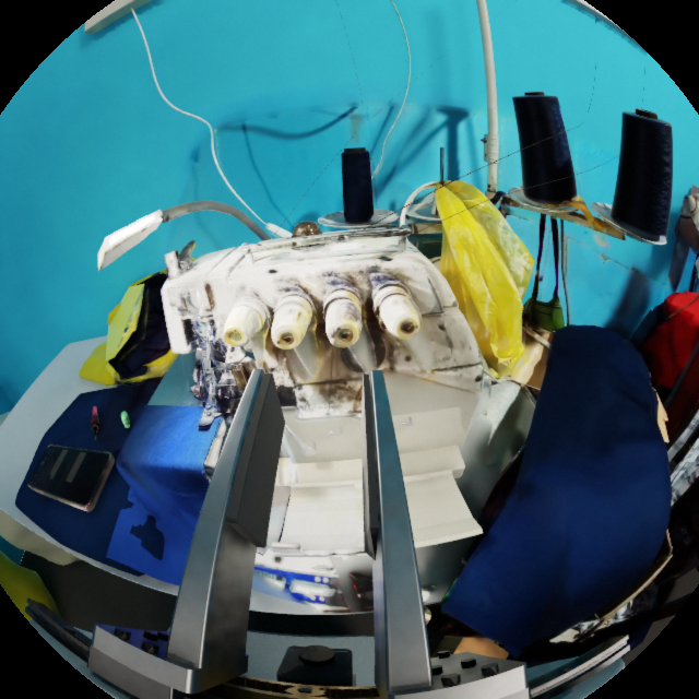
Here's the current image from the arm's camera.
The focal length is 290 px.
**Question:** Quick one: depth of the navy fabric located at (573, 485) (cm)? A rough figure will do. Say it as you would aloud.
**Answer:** sixteen centimetres

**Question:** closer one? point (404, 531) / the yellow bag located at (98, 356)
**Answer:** point (404, 531)

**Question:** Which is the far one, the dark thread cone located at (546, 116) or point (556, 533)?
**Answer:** the dark thread cone located at (546, 116)

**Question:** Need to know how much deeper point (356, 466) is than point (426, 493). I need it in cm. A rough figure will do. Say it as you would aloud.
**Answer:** four centimetres

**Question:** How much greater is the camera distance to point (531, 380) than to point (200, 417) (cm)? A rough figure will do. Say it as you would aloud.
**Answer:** thirteen centimetres

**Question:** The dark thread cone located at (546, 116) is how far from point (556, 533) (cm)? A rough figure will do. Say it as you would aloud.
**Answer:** forty-three centimetres

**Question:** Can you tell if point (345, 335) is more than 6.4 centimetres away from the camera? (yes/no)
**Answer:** yes

